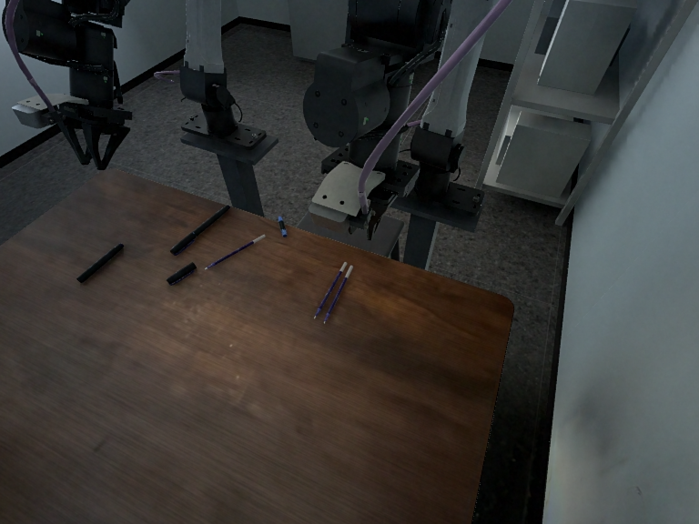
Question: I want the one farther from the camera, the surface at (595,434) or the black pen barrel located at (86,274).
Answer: The surface at (595,434).

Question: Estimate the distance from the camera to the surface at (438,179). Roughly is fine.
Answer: 70 centimeters.

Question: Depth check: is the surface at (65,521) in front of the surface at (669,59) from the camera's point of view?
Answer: Yes.

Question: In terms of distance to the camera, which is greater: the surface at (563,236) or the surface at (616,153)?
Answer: The surface at (563,236).

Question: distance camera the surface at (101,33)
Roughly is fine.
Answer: 56 centimeters.

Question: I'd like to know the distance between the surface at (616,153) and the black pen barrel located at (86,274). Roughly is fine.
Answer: 173 centimeters.

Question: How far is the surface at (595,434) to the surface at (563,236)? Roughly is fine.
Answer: 108 centimeters.

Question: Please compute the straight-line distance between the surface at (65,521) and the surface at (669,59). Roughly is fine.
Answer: 185 centimeters.

